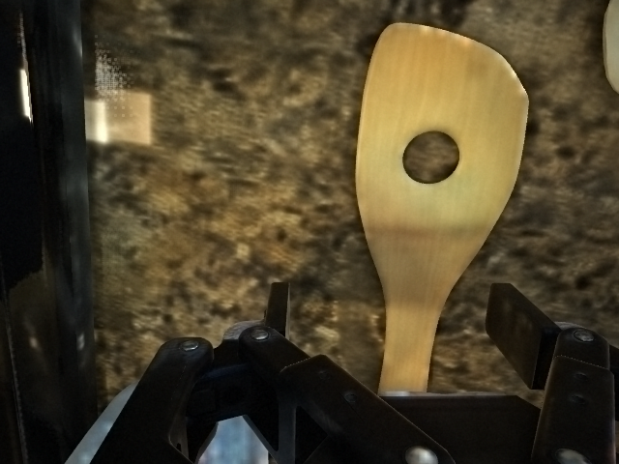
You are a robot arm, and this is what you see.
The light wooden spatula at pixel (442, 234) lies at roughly 16.2 cm from the camera.
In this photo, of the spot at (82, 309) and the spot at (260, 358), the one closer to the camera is the spot at (260, 358).
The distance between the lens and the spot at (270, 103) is 14.9 cm.
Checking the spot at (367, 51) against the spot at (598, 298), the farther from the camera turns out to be the spot at (598, 298).
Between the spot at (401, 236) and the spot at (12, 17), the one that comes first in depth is the spot at (12, 17).
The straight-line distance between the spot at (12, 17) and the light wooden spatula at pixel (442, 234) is 16.0 cm.
